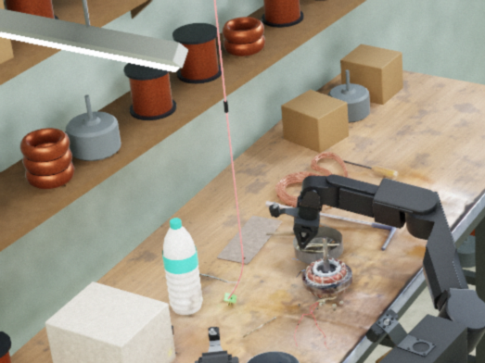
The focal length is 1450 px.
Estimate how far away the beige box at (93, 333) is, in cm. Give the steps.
Actual size ≈ 33.2 cm
Opposite edges: (49, 319), (172, 360)
Size in pixels = √((172 - 49)² + (360 - 319)²) = 130 px
Depth = focal length · actual size / size in pixels = 1450 · 33.2 / 130 = 370.3 cm
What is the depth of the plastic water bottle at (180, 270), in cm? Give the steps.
Actual size ≈ 8.5 cm
Opposite edges: (166, 273), (198, 268)
Size in pixels = √((198 - 166)² + (273 - 268)²) = 32 px
Depth = focal length · actual size / size in pixels = 1450 · 8.5 / 32 = 385.2 cm
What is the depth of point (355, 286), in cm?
394.4
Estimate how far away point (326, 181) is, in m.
3.87
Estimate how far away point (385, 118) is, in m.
4.74
